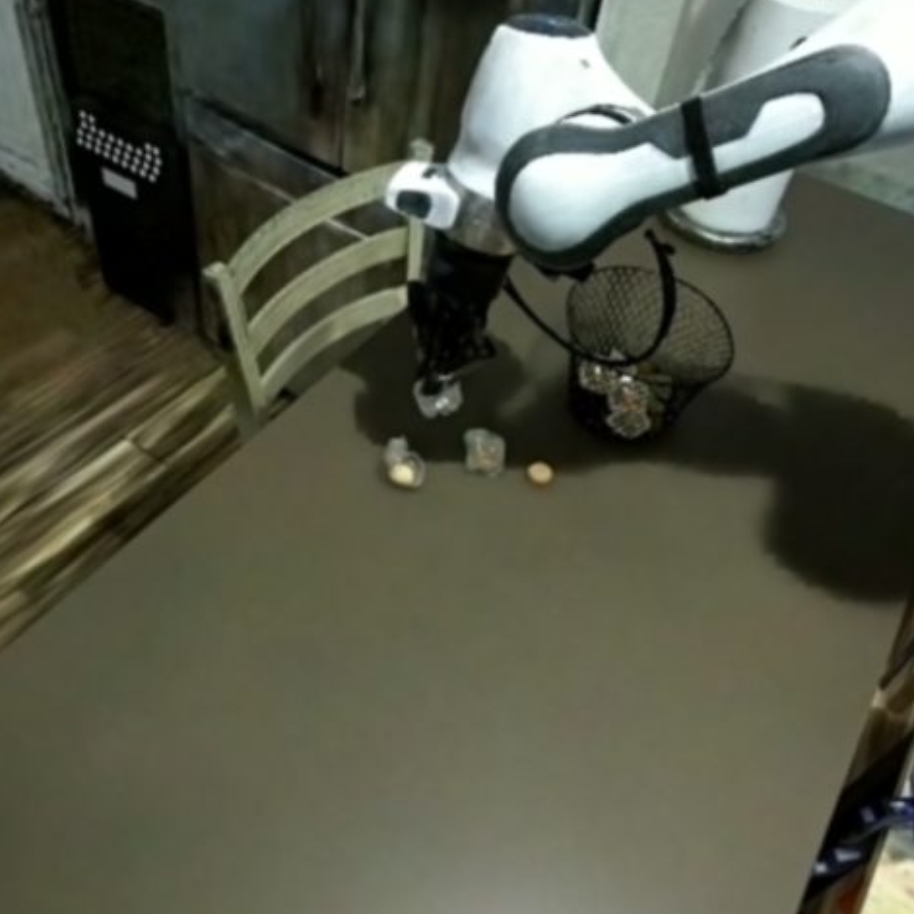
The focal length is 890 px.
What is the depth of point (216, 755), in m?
0.71
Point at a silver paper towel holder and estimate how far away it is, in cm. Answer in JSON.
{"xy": [691, 235], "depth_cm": 123.3}
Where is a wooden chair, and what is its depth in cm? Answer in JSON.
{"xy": [257, 389], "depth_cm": 119.0}
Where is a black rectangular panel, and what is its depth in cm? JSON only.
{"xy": [150, 268], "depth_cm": 233.5}
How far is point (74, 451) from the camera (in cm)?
212.1
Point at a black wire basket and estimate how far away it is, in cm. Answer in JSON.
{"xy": [577, 408], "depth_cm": 98.2}
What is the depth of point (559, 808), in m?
0.71
